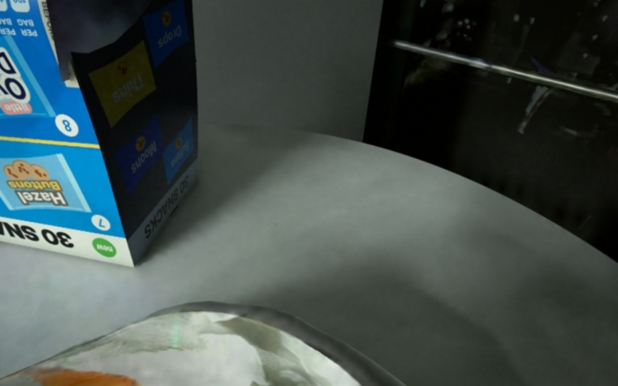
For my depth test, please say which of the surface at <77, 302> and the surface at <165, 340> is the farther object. the surface at <77, 302>
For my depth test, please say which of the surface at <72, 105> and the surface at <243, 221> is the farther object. the surface at <243, 221>
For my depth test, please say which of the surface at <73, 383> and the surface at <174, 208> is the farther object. the surface at <174, 208>
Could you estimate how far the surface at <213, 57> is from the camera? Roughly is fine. 95 cm
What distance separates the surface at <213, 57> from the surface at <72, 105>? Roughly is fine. 75 cm
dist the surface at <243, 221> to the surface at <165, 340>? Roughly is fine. 19 cm
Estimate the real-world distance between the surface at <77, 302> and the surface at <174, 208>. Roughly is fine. 13 cm
